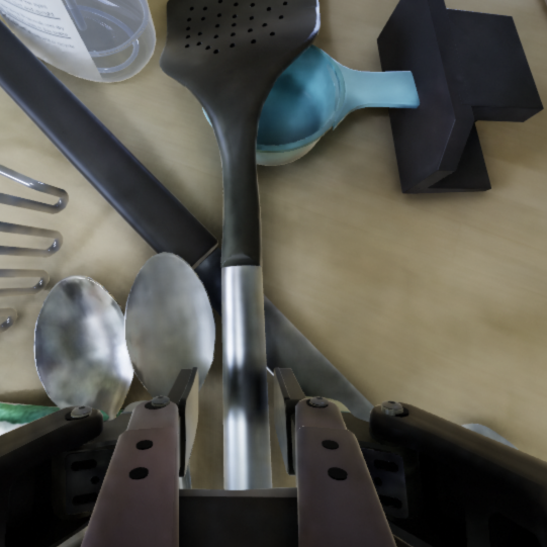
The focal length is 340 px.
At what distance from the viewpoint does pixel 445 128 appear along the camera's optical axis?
15.5 cm

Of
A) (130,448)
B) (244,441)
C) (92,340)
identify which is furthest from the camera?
(92,340)

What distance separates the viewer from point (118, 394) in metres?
0.151

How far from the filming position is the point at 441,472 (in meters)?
0.089

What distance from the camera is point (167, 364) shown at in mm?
158

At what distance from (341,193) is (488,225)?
0.079 m

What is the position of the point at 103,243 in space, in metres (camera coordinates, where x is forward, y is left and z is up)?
(0.169, 0.091, 0.017)

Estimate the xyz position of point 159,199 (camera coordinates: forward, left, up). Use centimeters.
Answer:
(15.6, 5.6, 3.7)

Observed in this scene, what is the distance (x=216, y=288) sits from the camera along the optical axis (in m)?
0.164

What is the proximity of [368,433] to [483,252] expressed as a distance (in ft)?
0.449

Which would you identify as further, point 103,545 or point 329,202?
point 329,202

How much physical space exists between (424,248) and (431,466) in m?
0.118

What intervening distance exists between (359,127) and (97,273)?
168 millimetres

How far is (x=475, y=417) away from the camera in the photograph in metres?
0.172

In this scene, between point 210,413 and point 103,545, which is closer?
point 103,545

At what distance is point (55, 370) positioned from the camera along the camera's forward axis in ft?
0.483

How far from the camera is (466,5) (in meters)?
0.225
